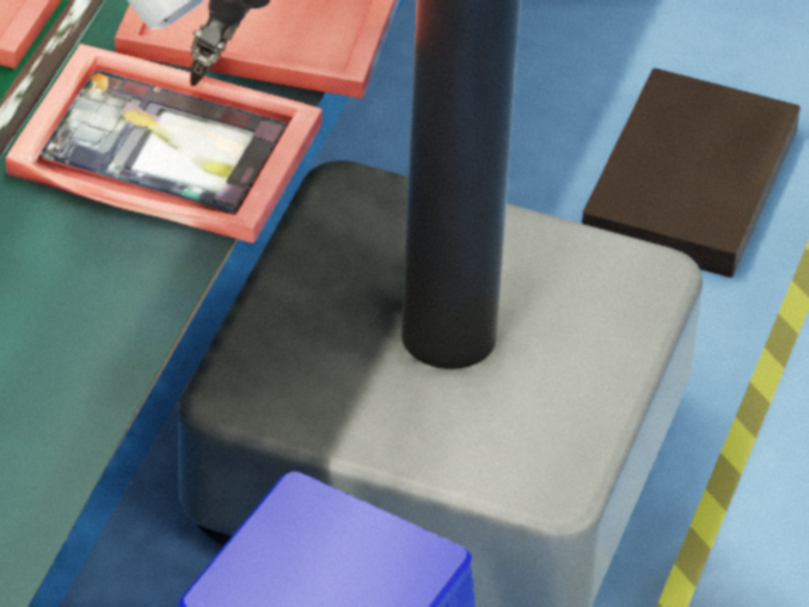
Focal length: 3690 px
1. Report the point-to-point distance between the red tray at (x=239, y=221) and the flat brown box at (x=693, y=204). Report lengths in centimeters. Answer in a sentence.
The Euclidean distance from the red tray at (x=239, y=221) to the flat brown box at (x=693, y=204) measures 126 centimetres.
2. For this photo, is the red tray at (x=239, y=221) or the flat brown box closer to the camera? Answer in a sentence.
Between the red tray at (x=239, y=221) and the flat brown box, the one that comes first in depth is the red tray.
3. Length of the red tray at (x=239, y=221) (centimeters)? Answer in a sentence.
Along its longest axis, the red tray at (x=239, y=221) measures 34 centimetres.
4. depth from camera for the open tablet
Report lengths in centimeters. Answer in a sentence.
The estimated depth of the open tablet from the camera is 452 centimetres.
